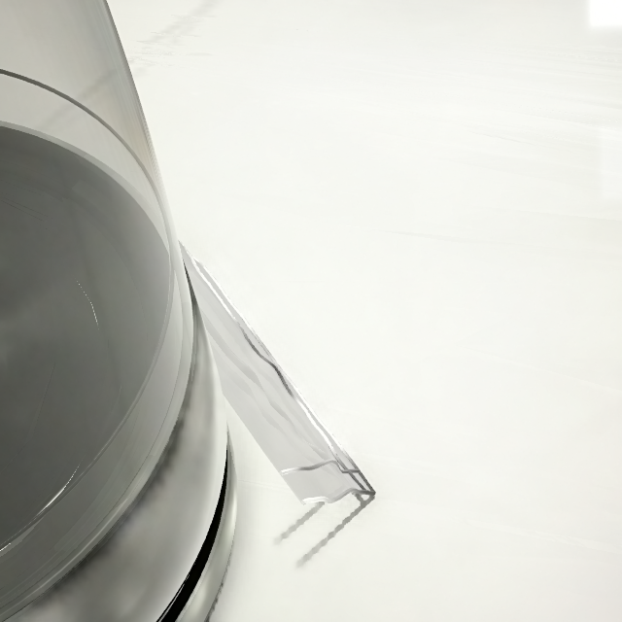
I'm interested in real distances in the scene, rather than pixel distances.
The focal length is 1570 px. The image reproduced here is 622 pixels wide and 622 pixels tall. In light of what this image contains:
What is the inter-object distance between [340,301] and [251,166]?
56 millimetres

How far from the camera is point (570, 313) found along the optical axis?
0.390m

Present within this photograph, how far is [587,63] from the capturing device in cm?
44.7

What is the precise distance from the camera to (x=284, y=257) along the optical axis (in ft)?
1.348

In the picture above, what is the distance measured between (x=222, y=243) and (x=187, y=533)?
117 millimetres

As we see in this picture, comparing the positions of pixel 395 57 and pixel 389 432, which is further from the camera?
pixel 395 57

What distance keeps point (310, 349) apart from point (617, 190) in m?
0.094

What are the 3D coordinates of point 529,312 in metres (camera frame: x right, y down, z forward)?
(0.054, 0.000, 0.392)

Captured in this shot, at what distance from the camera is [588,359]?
38.1cm

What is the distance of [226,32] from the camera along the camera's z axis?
47.0 cm

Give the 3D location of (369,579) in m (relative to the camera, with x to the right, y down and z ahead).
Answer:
(0.013, 0.059, 0.348)

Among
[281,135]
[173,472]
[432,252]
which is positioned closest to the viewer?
[173,472]

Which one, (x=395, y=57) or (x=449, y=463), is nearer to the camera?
(x=449, y=463)

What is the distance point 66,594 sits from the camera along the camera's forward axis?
0.942 ft

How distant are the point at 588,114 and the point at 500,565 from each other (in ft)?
0.474

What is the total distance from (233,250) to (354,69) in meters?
0.075

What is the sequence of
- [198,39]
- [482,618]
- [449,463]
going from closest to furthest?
1. [482,618]
2. [449,463]
3. [198,39]

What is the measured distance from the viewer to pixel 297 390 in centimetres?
38.1

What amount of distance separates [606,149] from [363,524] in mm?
133

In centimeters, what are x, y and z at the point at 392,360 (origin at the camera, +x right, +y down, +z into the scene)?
(2.0, 1.2, 38.6)

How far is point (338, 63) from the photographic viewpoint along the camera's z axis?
0.456m

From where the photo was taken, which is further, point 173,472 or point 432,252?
point 432,252

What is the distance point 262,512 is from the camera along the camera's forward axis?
0.362m
